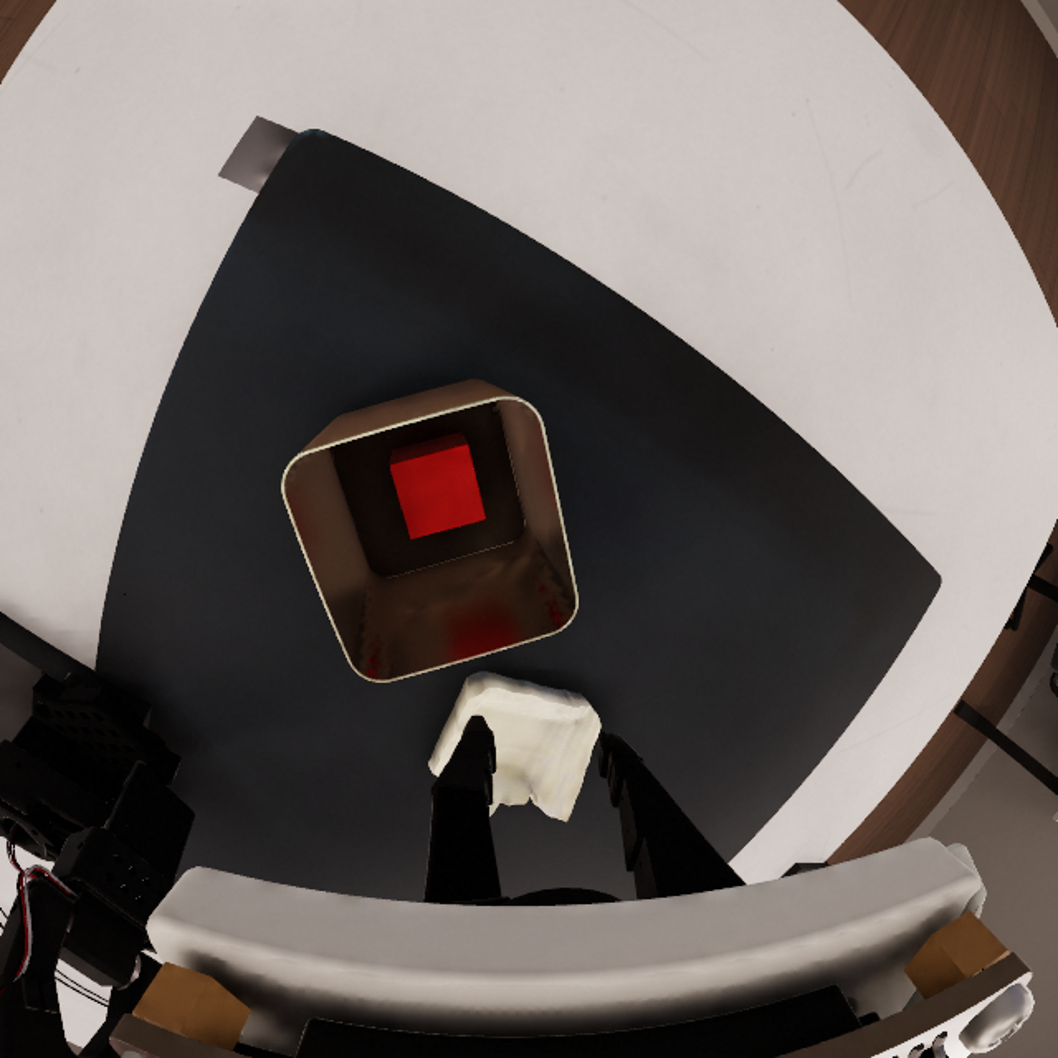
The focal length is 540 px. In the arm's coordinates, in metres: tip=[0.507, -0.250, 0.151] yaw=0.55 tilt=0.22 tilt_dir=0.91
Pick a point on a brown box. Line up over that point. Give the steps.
Brown box: at (521, 594)
Going straight down, the gripper lands at: (492, 575)
Gap right in the image ≈ 0.004 m
Gap up in the image ≈ 0.014 m (measured parallel to the ground, though from here the point appears below the landing spot)
Image right, in the arm's axes = (cos(yaw), sin(yaw)) = (cos(0.55), sin(0.55)) = (0.853, 0.523)
Image up, in the arm's axes = (-sin(yaw), cos(yaw)) = (-0.523, 0.853)
Move = gap right · image right + gap up · image up = 0.004 · (0.853, 0.523) + 0.014 · (-0.523, 0.853) = (-0.004, 0.014) m
Goal = tip + move = (0.507, -0.250) + (-0.004, 0.014) = (0.503, -0.236) m
Length of the move = √((-0.004)² + 0.014²) = 0.015 m
Lined up before the move (within 0.02 m)? 0.015 < 0.02, so yes
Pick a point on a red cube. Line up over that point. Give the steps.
Red cube: at (438, 506)
Going straight down, the gripper lands at: (492, 575)
Gap right in the image ≈ -0.023 m
Gap up in the image ≈ 0.043 m
Image right, in the arm's axes = (cos(yaw), sin(yaw)) = (cos(0.55), sin(0.55)) = (0.853, 0.523)
Image up, in the arm's axes = (-sin(yaw), cos(yaw)) = (-0.523, 0.853)
Move = gap right · image right + gap up · image up = -0.023 · (0.853, 0.523) + 0.043 · (-0.523, 0.853) = (-0.042, 0.025) m
Goal = tip + move = (0.507, -0.250) + (-0.042, 0.025) = (0.465, -0.225) m
Length of the move = √((-0.042)² + 0.025²) = 0.049 m
Lined up before the move (within 0.02 m)? 0.049 ≥ 0.02, so no
